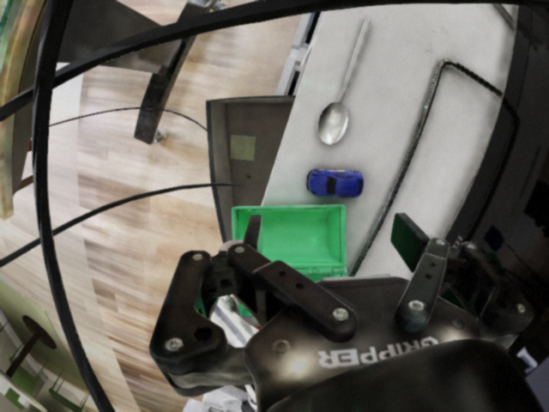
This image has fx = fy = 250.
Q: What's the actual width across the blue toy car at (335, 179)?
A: It's about 3.3 centimetres across.
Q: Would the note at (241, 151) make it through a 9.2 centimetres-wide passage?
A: Yep
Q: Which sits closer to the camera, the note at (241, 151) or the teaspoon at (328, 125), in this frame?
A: The teaspoon, by the look of it.
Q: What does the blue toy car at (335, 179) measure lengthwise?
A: Maybe 7.1 centimetres.
